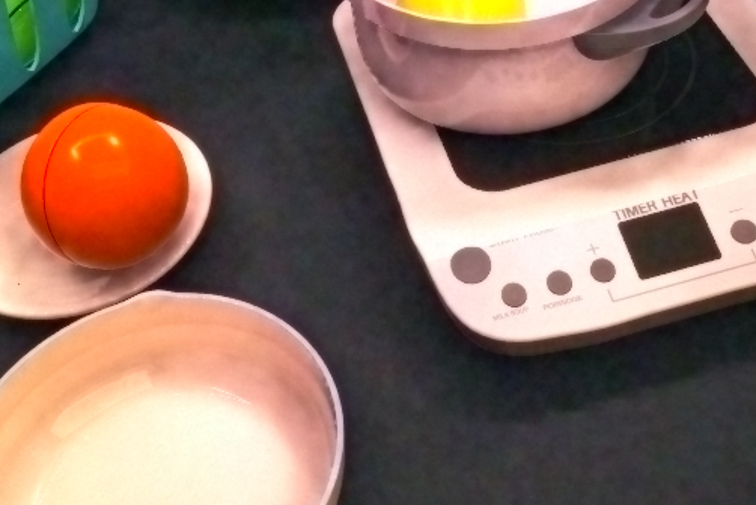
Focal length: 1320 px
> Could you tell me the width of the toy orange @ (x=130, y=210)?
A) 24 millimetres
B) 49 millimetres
B) 49 millimetres
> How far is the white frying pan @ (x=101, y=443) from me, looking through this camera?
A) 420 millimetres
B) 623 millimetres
A) 420 millimetres
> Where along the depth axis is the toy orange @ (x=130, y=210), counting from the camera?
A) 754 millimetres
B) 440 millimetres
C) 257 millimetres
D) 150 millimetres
B) 440 millimetres
